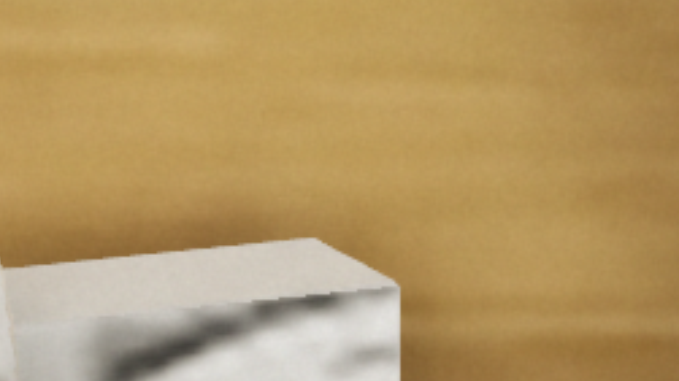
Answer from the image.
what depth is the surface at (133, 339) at about 76 mm
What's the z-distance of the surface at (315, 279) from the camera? about 83 mm
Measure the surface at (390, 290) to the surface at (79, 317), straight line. about 19 mm
